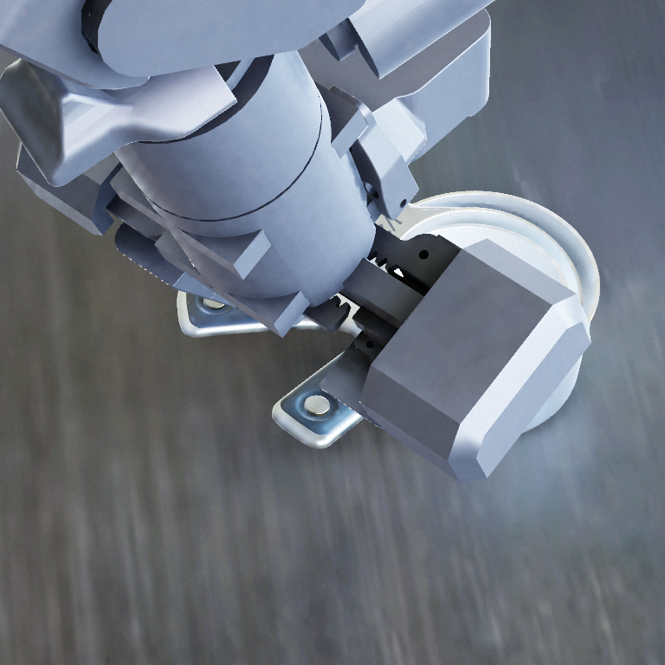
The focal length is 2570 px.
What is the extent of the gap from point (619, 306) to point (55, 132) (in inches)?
14.42

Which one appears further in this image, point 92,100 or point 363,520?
point 363,520

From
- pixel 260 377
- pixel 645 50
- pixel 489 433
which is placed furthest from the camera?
pixel 645 50

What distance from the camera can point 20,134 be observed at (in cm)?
66.8

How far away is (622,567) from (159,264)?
0.681ft

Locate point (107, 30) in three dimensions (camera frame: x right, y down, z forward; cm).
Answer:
(-5.3, -7.1, 60.6)

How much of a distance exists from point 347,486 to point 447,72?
8.53 inches

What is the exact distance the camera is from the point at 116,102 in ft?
2.152

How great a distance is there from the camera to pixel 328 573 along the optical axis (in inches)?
35.22

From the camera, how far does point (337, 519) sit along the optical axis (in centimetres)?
90.9

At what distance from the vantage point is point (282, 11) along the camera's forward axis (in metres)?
0.632

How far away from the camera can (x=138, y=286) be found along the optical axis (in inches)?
38.57

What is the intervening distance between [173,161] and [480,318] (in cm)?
11.1

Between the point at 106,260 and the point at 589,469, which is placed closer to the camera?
the point at 589,469

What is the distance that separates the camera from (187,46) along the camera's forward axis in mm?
623

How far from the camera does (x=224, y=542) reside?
0.903 m

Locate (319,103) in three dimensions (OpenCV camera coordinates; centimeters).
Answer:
(-0.4, -6.3, 70.8)

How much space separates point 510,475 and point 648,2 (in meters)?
0.258

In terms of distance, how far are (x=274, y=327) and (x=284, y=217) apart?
48mm

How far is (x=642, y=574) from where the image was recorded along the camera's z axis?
2.934 feet

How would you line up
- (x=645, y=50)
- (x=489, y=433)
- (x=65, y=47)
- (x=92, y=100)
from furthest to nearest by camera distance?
(x=645, y=50), (x=489, y=433), (x=92, y=100), (x=65, y=47)

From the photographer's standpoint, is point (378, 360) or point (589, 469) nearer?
point (378, 360)

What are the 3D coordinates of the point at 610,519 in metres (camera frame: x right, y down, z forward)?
(0.098, 0.066, 0.910)
